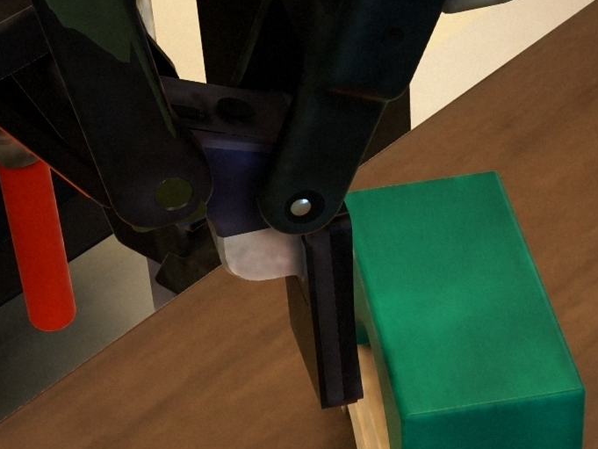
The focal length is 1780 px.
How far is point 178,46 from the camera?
5.627 ft

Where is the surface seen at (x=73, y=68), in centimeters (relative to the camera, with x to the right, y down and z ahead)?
(-2.8, -2.0, 22.5)

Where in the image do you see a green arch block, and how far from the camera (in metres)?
[464,407], 0.279 metres

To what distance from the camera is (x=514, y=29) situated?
1699 mm

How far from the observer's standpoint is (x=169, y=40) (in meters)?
1.723

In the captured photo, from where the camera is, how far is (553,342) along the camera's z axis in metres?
0.289

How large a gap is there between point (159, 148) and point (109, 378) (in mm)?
168

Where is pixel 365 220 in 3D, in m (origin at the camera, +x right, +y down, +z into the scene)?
(0.012, -0.001, 0.317)

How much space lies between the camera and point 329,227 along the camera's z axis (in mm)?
255

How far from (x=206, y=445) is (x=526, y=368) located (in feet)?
0.367

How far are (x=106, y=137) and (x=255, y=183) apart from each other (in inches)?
1.04

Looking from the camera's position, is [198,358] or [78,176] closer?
[198,358]

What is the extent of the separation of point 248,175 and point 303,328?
38 mm

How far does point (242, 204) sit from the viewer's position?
252 mm

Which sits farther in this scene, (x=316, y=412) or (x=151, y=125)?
(x=316, y=412)

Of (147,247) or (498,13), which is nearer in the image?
(147,247)

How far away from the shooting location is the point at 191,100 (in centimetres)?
25.1

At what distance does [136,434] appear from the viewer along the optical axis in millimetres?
382
